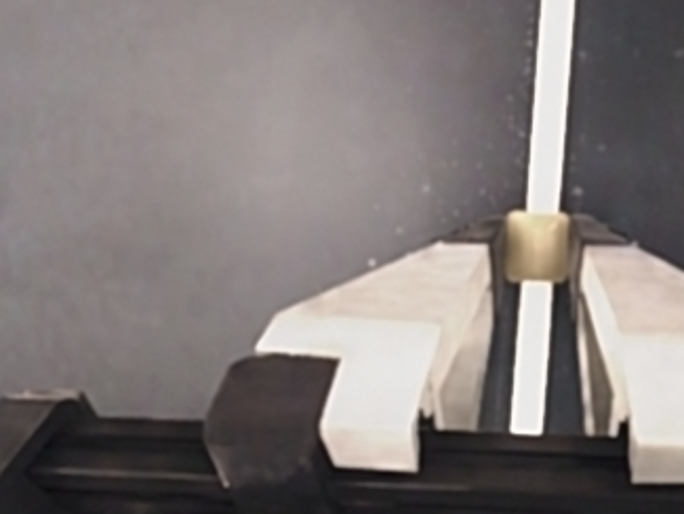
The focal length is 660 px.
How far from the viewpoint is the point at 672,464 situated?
2.68 inches

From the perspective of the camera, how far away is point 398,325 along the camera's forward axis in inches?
3.62

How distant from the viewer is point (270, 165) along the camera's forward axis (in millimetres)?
216

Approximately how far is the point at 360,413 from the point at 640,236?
0.449 ft

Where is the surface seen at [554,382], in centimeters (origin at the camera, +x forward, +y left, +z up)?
(19.3, -6.6, -3.9)

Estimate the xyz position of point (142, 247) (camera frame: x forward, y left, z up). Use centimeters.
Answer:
(23.0, 5.8, 0.2)

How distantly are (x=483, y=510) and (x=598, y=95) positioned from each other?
0.462 ft

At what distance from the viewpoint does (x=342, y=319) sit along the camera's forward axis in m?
0.095

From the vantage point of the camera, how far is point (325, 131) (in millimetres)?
210

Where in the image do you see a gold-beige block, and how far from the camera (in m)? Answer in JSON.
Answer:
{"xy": [531, 262], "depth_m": 0.154}

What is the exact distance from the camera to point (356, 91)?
0.207 m

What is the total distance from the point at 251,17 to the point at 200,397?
118 mm

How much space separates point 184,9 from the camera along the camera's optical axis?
22.1cm

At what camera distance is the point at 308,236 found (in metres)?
0.214
